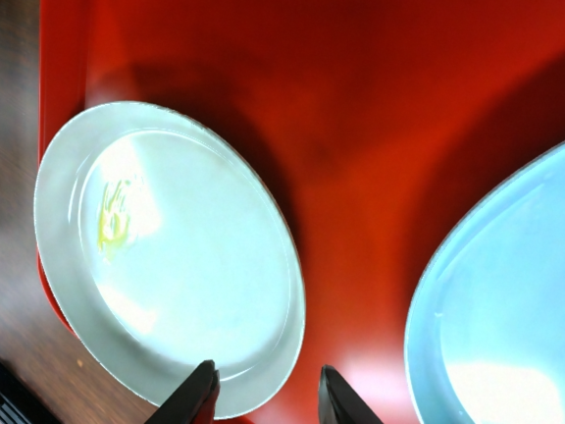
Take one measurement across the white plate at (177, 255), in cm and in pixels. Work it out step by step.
True size ~ 18.5 cm
Opposite edges: (94, 106), (247, 413)
Apparent size = sqrt((247 - 94)**2 + (413 - 106)**2) = 343 px
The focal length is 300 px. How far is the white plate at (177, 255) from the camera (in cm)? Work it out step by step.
Depth = focal length * true size / apparent size = 300 * 18.5 / 343 = 16.2 cm
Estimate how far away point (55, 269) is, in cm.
20.7
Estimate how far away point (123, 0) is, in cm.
15.2
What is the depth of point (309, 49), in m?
0.123
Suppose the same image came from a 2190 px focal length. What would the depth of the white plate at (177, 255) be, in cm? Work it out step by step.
Depth = focal length * true size / apparent size = 2190 * 18.5 / 343 = 118.1 cm
